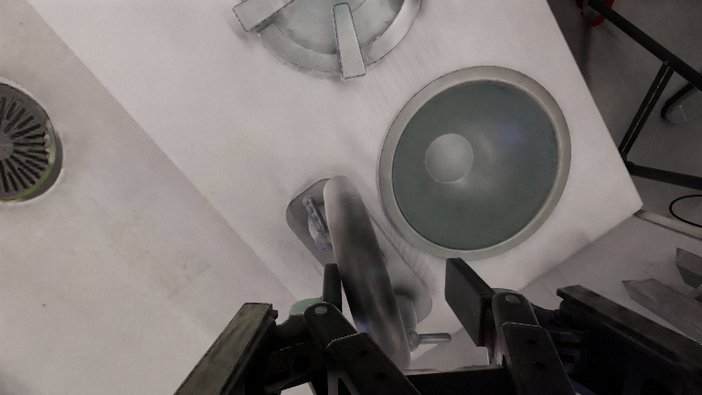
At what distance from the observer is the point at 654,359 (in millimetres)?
92

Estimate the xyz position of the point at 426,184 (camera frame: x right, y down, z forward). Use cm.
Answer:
(7.6, -1.3, 35.7)

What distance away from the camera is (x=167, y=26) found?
0.248m

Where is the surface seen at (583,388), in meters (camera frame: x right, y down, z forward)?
(0.073, 0.060, 0.111)

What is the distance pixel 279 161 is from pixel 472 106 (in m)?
0.184

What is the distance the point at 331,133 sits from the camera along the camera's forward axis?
27.8 cm

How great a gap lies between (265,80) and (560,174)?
255 millimetres

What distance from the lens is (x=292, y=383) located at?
111 mm

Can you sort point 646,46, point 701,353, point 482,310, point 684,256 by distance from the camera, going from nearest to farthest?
point 701,353, point 482,310, point 684,256, point 646,46

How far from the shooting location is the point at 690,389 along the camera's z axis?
0.262 ft

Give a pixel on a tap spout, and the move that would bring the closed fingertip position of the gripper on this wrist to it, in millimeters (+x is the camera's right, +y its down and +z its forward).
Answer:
(374, 305), offset (-10, 4, -32)

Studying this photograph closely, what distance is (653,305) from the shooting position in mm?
238

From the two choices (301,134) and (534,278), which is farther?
(534,278)

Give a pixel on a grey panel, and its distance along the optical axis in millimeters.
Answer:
(666, 223), 296 millimeters

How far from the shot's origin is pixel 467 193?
360mm

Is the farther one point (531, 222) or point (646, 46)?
point (646, 46)

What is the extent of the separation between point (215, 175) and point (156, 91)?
0.236 ft

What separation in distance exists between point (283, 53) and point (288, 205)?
110 millimetres

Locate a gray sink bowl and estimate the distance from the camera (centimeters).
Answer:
(508, 147), 34.0 centimeters

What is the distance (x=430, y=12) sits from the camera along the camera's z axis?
261 millimetres
